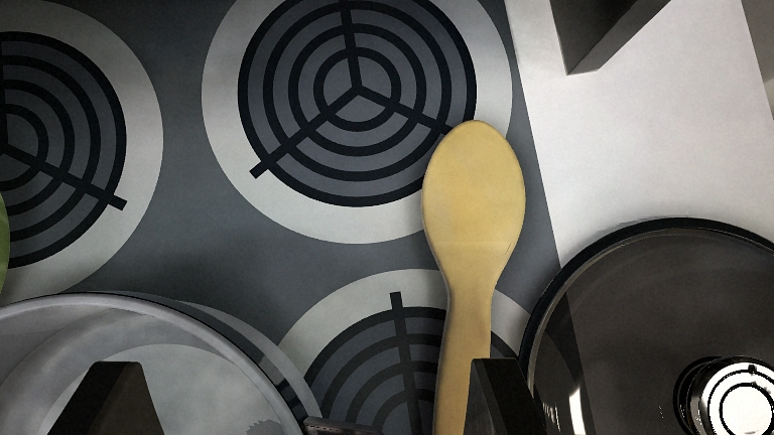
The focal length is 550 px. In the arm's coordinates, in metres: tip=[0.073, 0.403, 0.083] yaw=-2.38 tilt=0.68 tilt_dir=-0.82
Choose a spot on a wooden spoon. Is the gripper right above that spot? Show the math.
Wooden spoon: pixel (463, 206)
Spot straight below the gripper: (349, 334)
Offset right in the picture: about 0.040 m
Offset up in the picture: about 0.045 m
Picture right, in the arm's axes = (cos(yaw), sin(yaw)) = (cos(-2.38), sin(-2.38)) = (-0.724, -0.690)
Picture up, in the arm's axes = (-sin(yaw), cos(yaw)) = (0.690, -0.724)
Move = offset right * picture right + offset up * picture up = 0.040 * (-0.724, -0.690) + 0.045 * (0.690, -0.724) = (0.002, -0.060) m
Goal = tip + move = (0.073, 0.403) + (0.002, -0.060) = (0.075, 0.343) m
Distance to move = sqrt(0.002^2 + (-0.060)^2) = 0.060 m
Lined up (within 0.02 m)? 0.060 >= 0.02, so no
